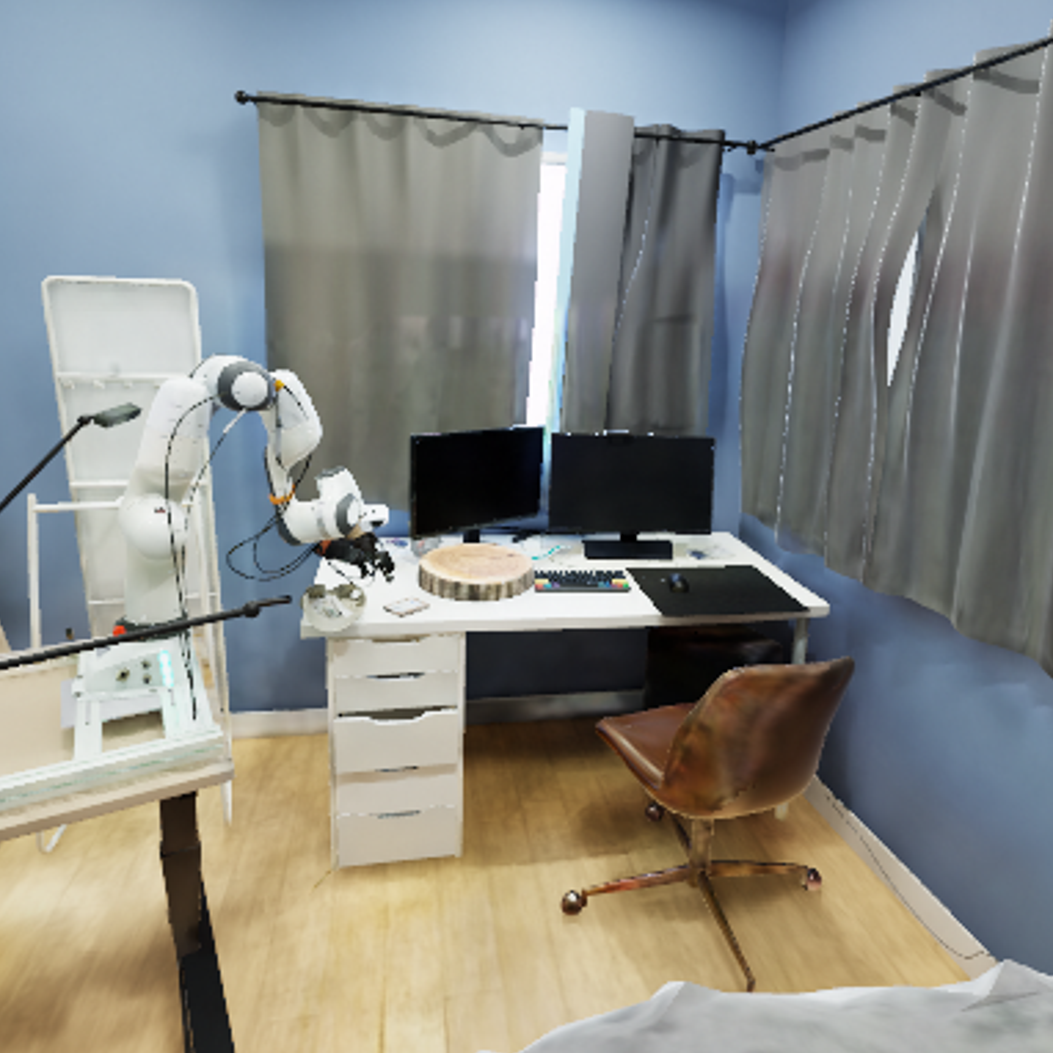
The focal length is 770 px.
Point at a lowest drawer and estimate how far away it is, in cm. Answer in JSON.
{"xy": [425, 825], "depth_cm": 216.9}
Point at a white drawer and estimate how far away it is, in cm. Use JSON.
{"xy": [395, 651], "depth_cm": 204.3}
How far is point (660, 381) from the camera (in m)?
2.714
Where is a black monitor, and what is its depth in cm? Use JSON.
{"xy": [494, 461], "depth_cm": 255.0}
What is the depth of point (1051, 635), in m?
1.590
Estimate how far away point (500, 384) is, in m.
2.629
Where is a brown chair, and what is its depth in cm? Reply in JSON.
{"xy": [759, 737], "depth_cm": 164.3}
